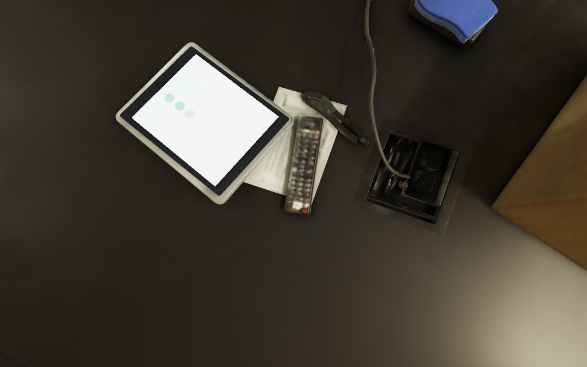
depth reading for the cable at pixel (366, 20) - 59.1 centimeters
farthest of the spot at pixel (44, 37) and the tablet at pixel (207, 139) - the spot at pixel (44, 37)
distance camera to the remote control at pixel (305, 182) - 59.8 centimeters
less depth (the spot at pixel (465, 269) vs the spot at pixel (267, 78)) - the spot at pixel (465, 269)
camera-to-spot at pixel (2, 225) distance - 71.7 centimeters
